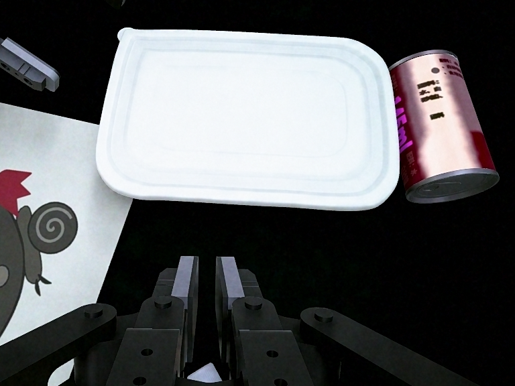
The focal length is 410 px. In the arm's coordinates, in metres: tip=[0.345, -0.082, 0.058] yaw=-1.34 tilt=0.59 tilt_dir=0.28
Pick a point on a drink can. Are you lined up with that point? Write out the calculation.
Drink can: pixel (460, 151)
Spot straight below the gripper: (210, 313)
Gap right in the image: about 0.146 m
Gap up in the image: about 0.090 m
Image right, in the arm's axes = (cos(yaw), sin(yaw)) = (cos(-1.34), sin(-1.34)) = (0.229, -0.973)
Image up, in the arm's axes = (-sin(yaw), cos(yaw)) = (0.973, 0.229)
Move = gap right * image right + gap up * image up = 0.146 * (0.229, -0.973) + 0.090 * (0.973, 0.229) = (0.121, -0.121) m
Goal = tip + move = (0.345, -0.082) + (0.121, -0.121) = (0.466, -0.203) m
Distance to move = sqrt(0.121^2 + (-0.121)^2) = 0.171 m
Lined up (within 0.02 m)? 0.171 >= 0.02, so no
